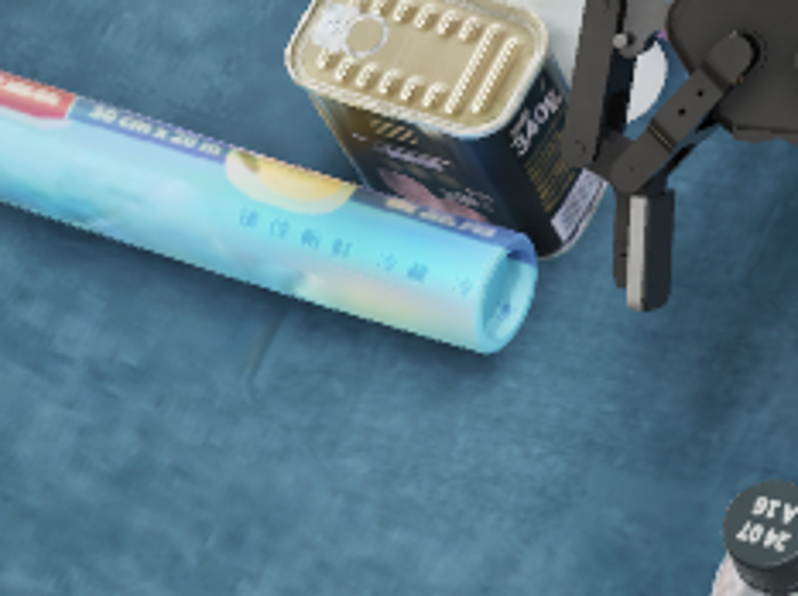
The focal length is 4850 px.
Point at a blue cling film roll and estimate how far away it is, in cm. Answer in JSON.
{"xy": [145, 200], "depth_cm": 178.4}
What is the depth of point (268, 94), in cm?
183.8
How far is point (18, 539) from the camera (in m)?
1.776
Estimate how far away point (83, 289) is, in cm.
182.0
